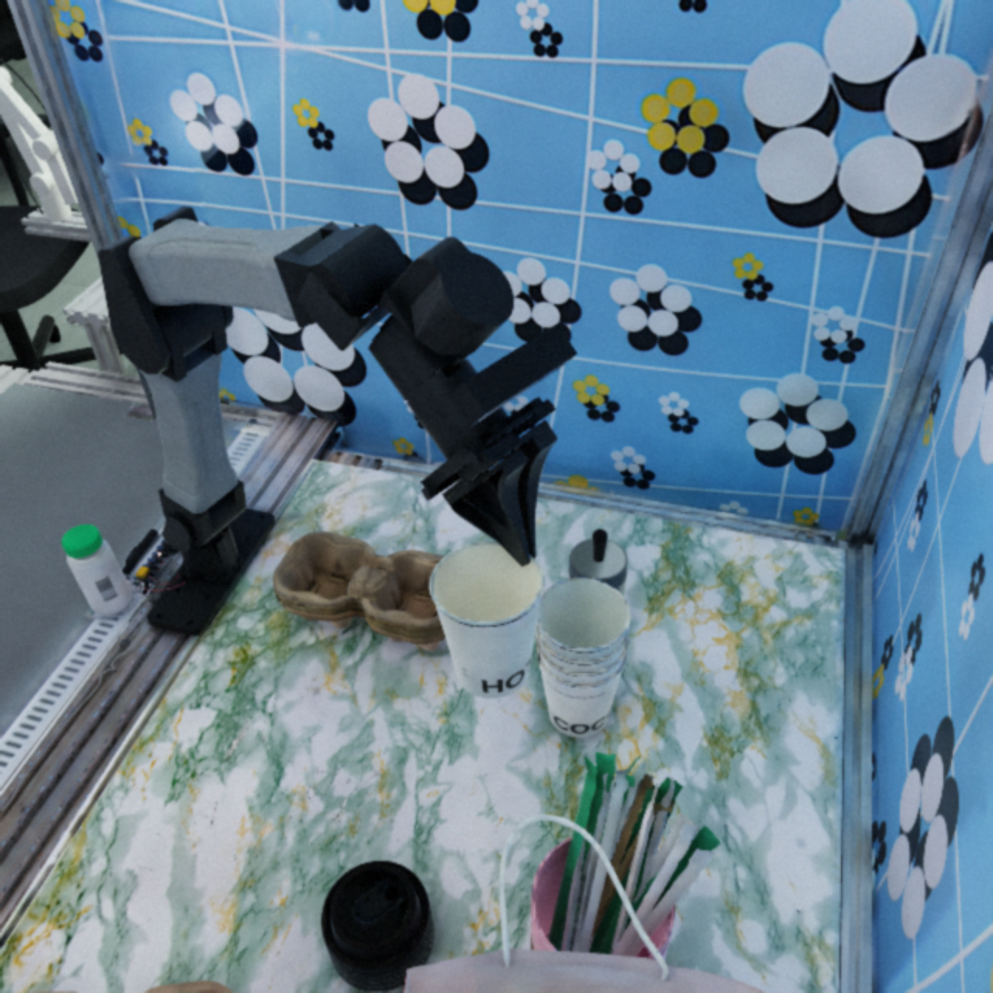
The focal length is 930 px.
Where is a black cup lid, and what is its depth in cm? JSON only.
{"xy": [356, 925], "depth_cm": 75.5}
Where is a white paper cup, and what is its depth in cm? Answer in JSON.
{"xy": [486, 595], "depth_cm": 77.7}
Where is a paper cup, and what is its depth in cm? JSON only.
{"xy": [577, 630], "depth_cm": 93.5}
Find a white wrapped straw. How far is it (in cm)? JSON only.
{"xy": [615, 813], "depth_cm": 69.1}
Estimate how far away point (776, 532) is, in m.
1.18
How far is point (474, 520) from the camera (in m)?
0.73
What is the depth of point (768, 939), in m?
0.80
